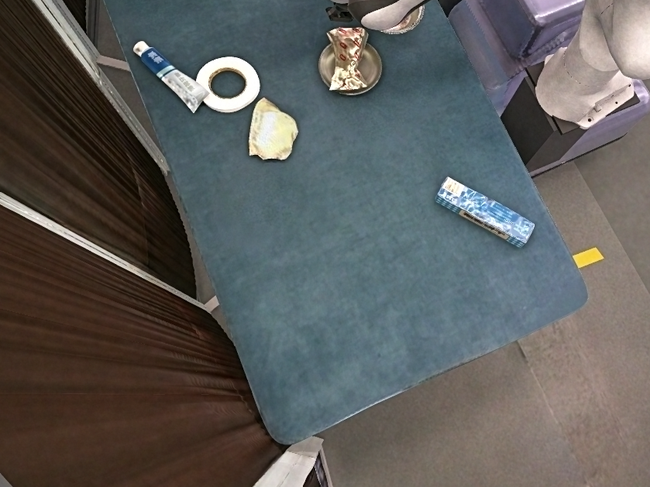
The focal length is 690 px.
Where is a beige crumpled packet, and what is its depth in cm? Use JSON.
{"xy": [263, 142], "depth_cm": 138.8}
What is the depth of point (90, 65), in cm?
146.8
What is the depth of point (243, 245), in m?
1.347
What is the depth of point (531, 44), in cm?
162.5
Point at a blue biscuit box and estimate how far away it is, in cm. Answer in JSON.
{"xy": [459, 204], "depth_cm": 136.7}
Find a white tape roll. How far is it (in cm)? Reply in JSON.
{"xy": [208, 77], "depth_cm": 143.2}
